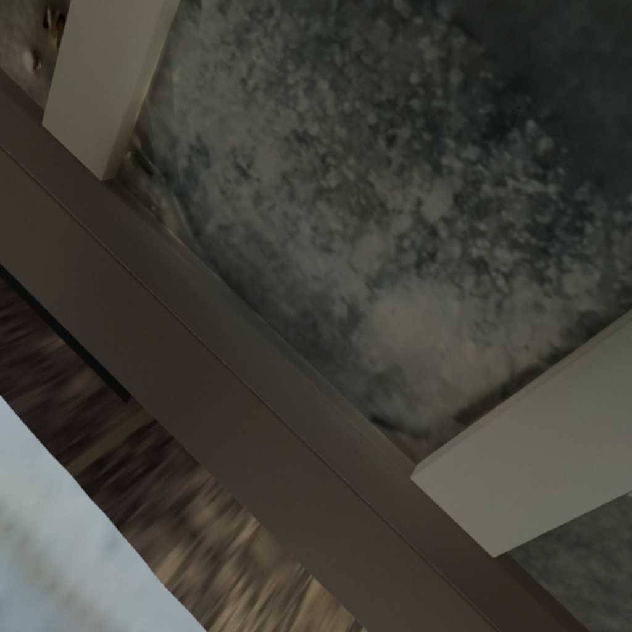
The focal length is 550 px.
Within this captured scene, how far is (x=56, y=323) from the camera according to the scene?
759 millimetres

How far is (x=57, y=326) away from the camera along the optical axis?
2.496 ft

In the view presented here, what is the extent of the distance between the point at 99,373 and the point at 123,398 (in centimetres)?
4.9

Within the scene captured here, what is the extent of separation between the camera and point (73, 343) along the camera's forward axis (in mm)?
759

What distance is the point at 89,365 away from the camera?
76.1 cm

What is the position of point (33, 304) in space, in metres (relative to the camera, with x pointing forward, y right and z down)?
(0.768, -0.395, -0.016)

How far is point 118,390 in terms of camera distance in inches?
29.65

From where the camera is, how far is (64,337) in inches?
30.07

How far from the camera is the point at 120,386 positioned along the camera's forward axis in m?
0.745

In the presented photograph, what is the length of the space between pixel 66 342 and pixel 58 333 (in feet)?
0.056

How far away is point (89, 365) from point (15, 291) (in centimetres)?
15.1

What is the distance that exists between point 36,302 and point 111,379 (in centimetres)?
15.2

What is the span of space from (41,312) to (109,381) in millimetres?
138

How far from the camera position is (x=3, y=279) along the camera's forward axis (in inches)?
30.63

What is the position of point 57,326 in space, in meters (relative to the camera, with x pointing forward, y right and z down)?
(0.761, -0.357, 0.015)

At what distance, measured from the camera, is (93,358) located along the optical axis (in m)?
0.750

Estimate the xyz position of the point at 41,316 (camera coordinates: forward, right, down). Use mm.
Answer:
(769, -383, 0)

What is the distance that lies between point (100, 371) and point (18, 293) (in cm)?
16.5
